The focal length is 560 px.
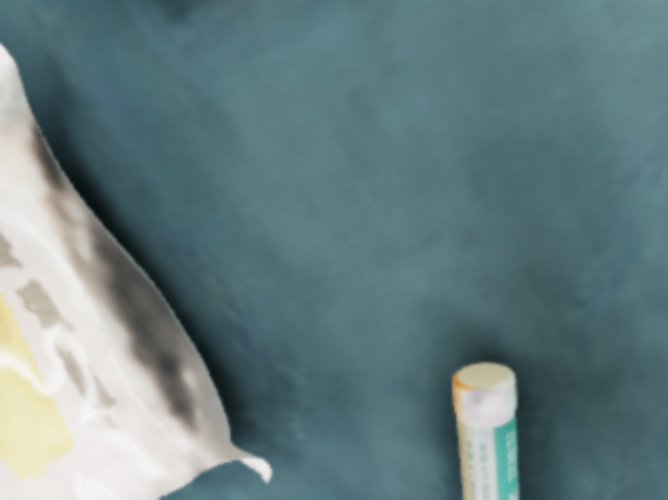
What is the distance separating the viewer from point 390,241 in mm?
138

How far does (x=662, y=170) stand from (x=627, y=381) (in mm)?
55

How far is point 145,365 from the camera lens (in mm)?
134

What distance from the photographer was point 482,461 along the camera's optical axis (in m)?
0.129

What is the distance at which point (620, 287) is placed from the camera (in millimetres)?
125

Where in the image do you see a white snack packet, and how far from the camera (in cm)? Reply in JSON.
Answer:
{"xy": [3, 293], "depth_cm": 13.6}

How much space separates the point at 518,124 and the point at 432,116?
0.019 meters

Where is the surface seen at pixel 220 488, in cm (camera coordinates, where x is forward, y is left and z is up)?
(16.9, 3.0, -7.0)

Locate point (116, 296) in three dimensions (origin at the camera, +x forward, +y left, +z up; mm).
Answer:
(139, 42, -12)

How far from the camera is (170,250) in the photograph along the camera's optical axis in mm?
154

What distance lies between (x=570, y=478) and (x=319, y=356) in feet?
0.256

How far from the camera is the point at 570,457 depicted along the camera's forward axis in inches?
5.45

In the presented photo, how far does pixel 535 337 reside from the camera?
13.4cm

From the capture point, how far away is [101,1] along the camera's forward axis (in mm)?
143
